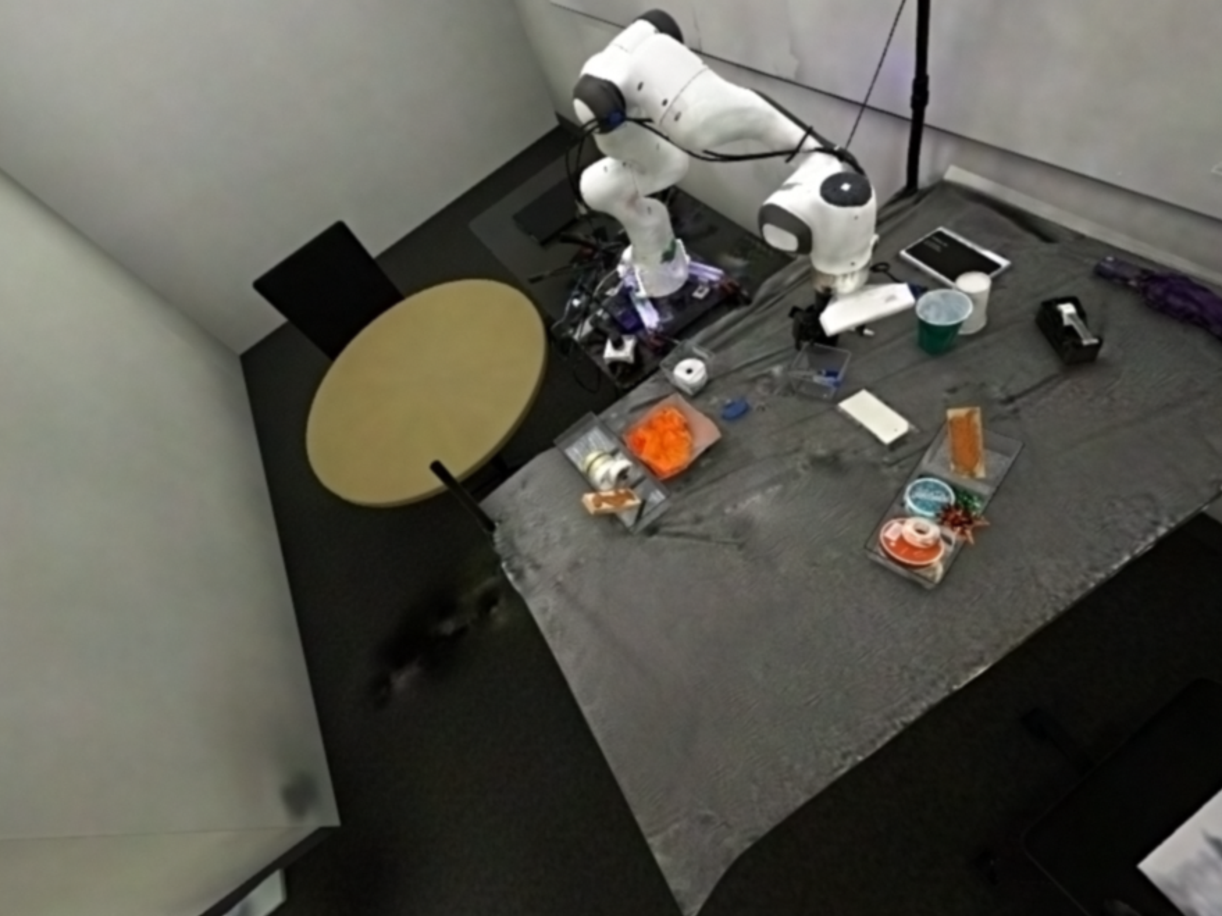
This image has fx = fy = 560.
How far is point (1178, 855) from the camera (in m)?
0.924
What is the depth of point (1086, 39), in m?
1.055
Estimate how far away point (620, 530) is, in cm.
130.6
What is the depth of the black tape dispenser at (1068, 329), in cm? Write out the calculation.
Physical size: about 14.7 cm
Edge pixels: (1050, 298), (1087, 362)
Apparent size = sqrt((1087 - 1050)^2 + (362 - 298)^2) = 74 px
Distance = focal length * physical size / apparent size = 560 * 14.7 / 74 = 111.2 cm
